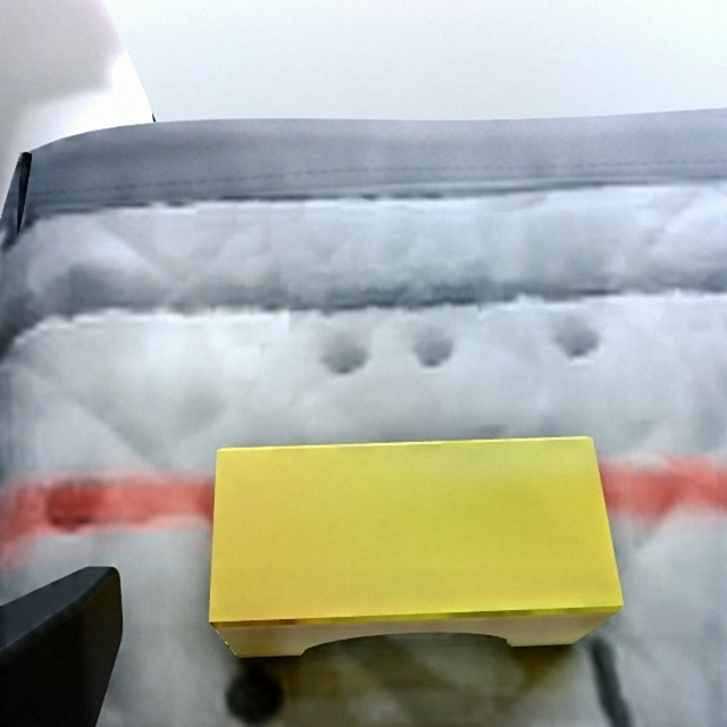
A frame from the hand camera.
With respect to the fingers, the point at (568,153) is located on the right.
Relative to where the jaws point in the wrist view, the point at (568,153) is 0.062 metres up.
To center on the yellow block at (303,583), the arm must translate left.
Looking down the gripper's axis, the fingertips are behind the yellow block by 0.008 metres.
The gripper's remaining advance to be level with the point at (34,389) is 0.059 metres.
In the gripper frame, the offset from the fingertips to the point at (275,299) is 0.027 metres left, 0.031 metres up and 0.073 metres forward.
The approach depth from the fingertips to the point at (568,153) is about 0.100 metres.
